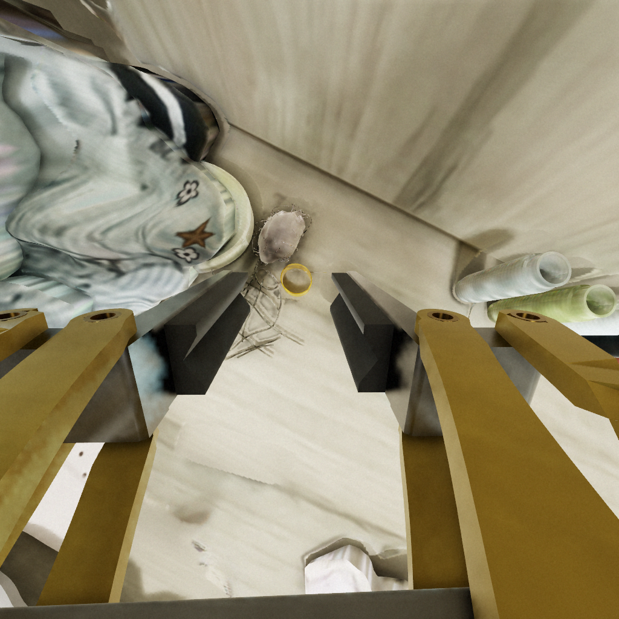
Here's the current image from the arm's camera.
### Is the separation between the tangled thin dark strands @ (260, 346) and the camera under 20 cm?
Yes

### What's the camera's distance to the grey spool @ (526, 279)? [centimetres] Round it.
11 cm

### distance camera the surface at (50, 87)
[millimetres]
114 mm

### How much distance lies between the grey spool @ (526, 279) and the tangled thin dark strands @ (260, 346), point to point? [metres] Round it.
0.13 m

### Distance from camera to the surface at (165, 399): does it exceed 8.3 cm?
No

